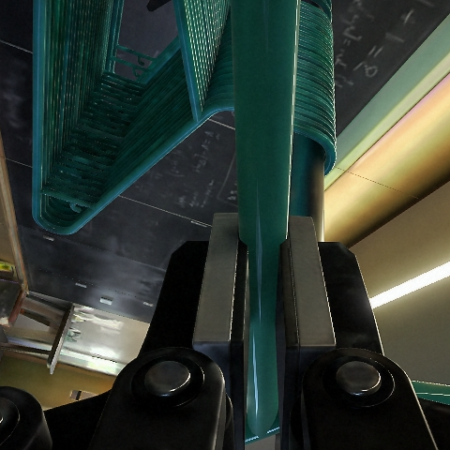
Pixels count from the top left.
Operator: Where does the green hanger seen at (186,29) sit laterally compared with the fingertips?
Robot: 1.8 inches left
